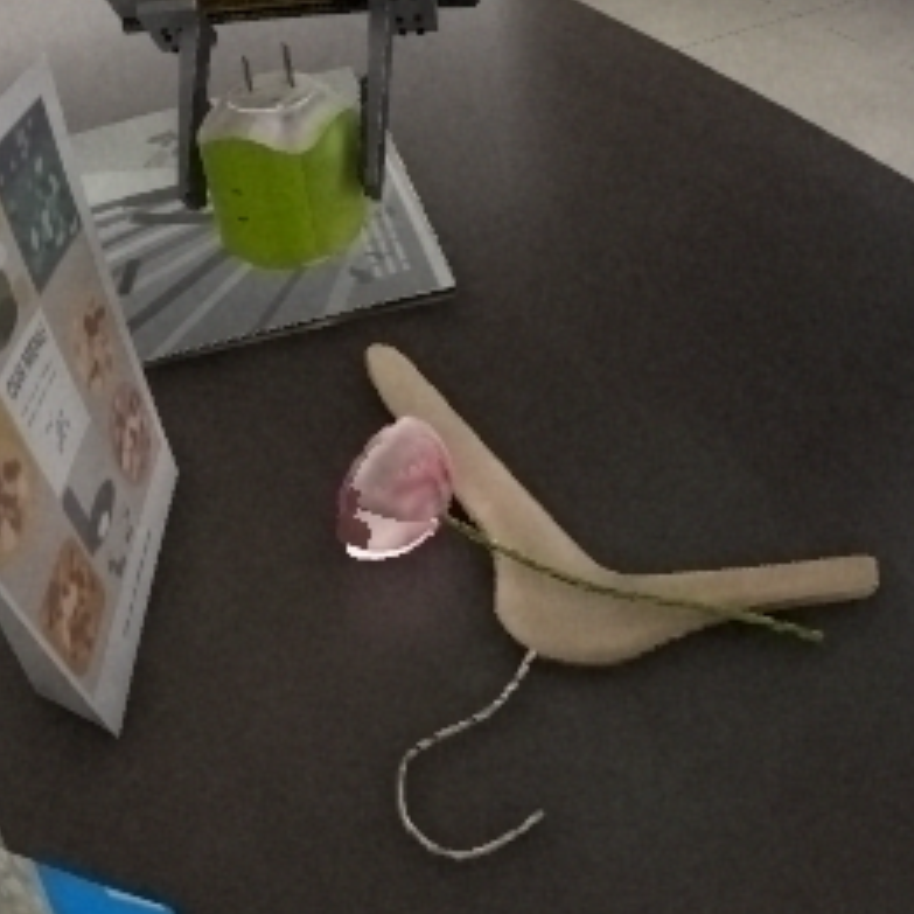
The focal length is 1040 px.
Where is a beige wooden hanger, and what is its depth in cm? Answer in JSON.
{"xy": [835, 579], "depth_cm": 40.0}
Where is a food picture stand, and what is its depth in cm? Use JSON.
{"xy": [19, 411], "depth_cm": 31.9}
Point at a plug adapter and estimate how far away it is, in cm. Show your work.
Location: (292, 211)
Edge pixels: (265, 73), (304, 269)
Size in the image = sqrt((304 - 265)^2 + (269 - 73)^2) = 200 px
Actual size: about 8.1 cm
Depth = focal length * actual size / size in the image = 1040 * 8.1 / 200 = 42.1 cm
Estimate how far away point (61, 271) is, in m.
0.349
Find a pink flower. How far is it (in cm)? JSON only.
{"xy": [376, 485], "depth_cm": 39.5}
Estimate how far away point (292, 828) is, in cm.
33.5
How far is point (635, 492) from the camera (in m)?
0.450
